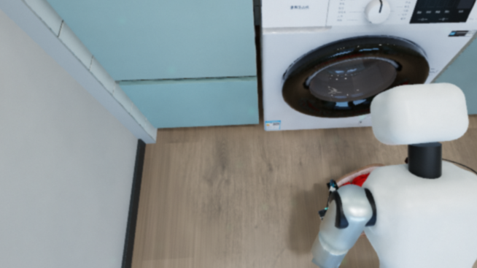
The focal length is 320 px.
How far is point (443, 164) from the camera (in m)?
0.727
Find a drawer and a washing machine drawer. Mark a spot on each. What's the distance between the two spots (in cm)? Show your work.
Drawer: at (163, 43), depth ~ 85.5 cm
Washing machine drawer: at (276, 14), depth ~ 77.7 cm
Gap in the image plane ~ 30.8 cm
Depth gap = 85.5 - 77.7 = 7.8 cm
Straight-line distance = sqrt(gap in the image plane**2 + depth gap**2) = sqrt(30.8**2 + 7.8**2) = 31.8 cm
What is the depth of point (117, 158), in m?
1.164
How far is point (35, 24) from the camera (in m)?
0.704
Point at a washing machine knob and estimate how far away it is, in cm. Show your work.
Location: (377, 15)
Edges: (369, 2), (385, 19)
Size in the image = sqrt((385 - 369)**2 + (19 - 2)**2) = 23 px
Real size ~ 5.8 cm
Depth = focal length * real size / size in the image = 320 * 5.8 / 23 = 80.7 cm
